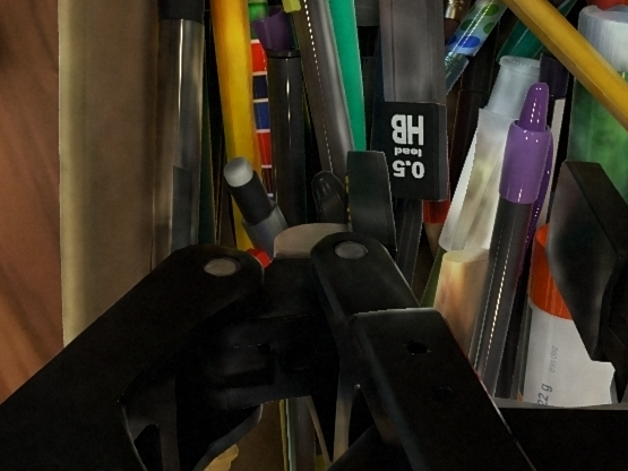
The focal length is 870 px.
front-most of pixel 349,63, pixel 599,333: Pixel 599,333.
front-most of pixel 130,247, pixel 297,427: Pixel 130,247.
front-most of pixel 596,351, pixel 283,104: Pixel 596,351.
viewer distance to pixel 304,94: 21.9 centimeters.
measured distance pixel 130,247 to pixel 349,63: 6.9 centimeters.
